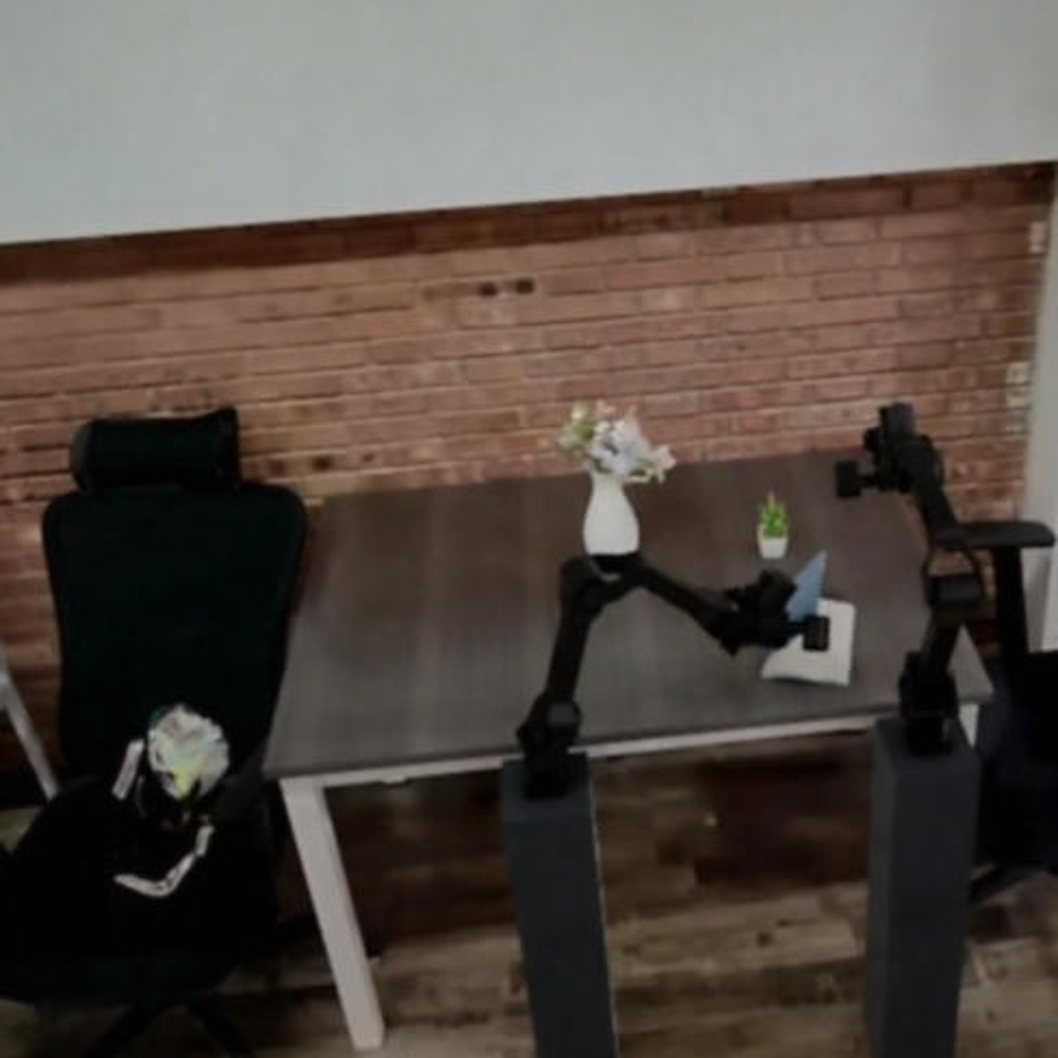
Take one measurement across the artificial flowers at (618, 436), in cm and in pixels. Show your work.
Physical span ≈ 14.7 cm
Edge pixels: (598, 472), (635, 409)
Apparent span = √((635 - 598)² + (472 - 409)²) = 73 px
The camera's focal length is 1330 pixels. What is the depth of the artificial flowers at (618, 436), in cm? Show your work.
Depth = focal length × physical span / apparent span = 1330 × 14.7 / 73 = 267.8 cm
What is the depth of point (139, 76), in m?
2.256
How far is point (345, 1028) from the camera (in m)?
2.616
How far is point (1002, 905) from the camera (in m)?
2.817
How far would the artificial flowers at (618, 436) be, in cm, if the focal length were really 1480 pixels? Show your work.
Depth = focal length × physical span / apparent span = 1480 × 14.7 / 73 = 298.0 cm
